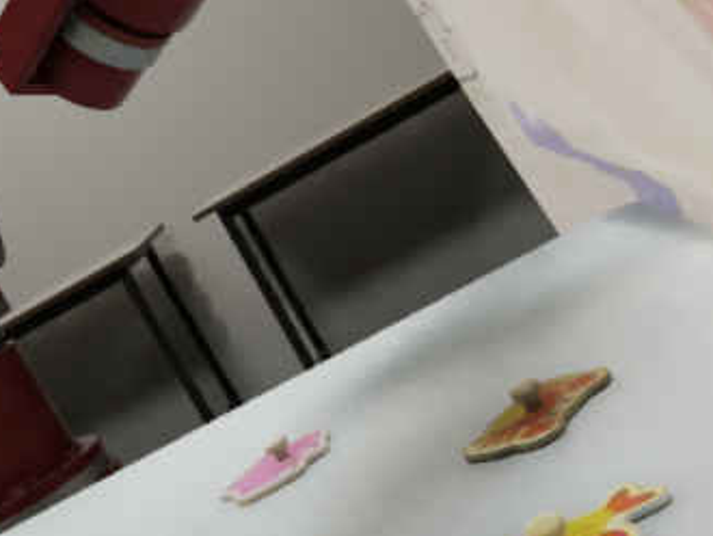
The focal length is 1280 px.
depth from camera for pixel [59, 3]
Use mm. 574mm, roughly.
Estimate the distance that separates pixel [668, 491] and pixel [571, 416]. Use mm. That's roughly 106mm.
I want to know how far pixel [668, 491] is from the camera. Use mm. Roughly 371mm from the viewpoint.
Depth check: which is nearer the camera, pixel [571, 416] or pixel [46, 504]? Going with pixel [571, 416].
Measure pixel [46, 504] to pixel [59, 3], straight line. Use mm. About 499mm apart.
